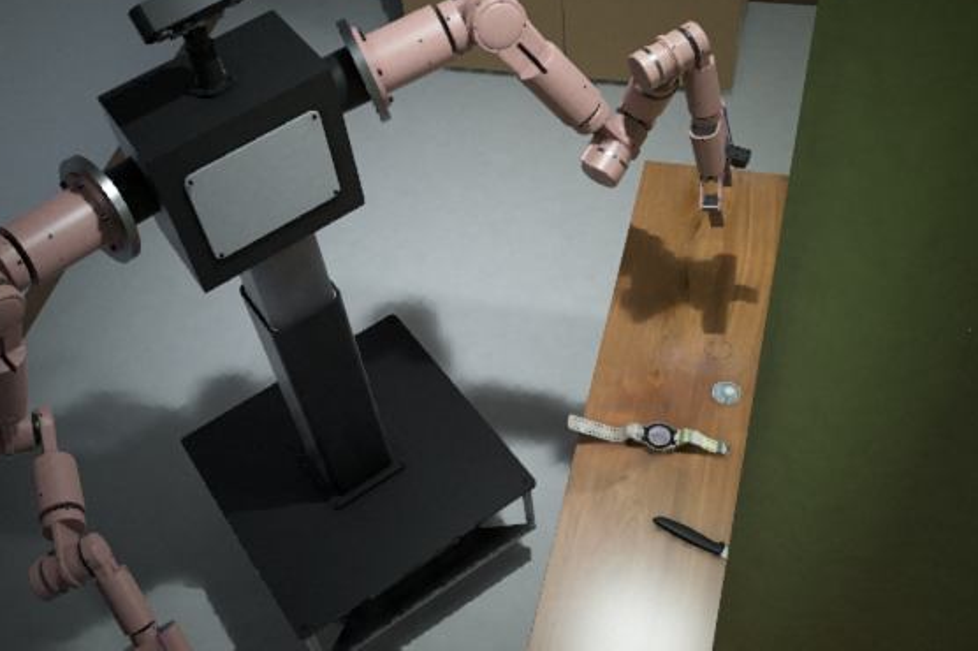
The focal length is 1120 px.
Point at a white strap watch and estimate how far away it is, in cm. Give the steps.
Position in the image: (658, 442)
Edge pixels: (573, 430), (726, 442)
Size in pixels = sqrt((726 - 573)^2 + (442 - 430)^2) = 153 px
Physical size ≈ 24.4 cm
Depth = focal length * physical size / size in pixels = 1120 * 24.4 / 153 = 178.6 cm
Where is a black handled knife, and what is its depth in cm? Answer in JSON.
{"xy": [681, 533], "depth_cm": 171.3}
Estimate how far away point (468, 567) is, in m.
2.381
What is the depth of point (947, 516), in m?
1.002
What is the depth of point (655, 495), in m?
1.773
